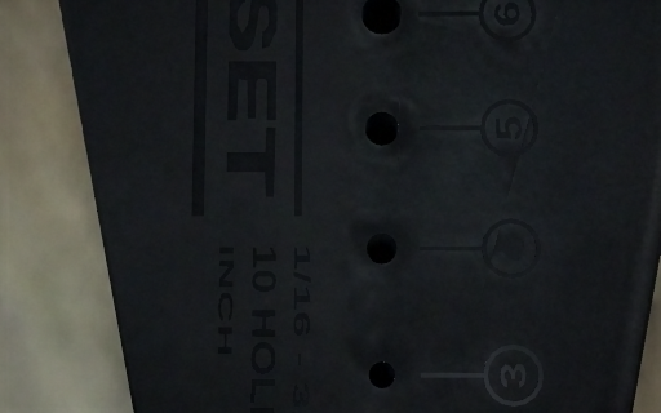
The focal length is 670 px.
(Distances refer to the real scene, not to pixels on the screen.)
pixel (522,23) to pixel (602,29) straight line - 1cm
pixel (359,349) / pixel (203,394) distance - 2cm
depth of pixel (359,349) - 9cm
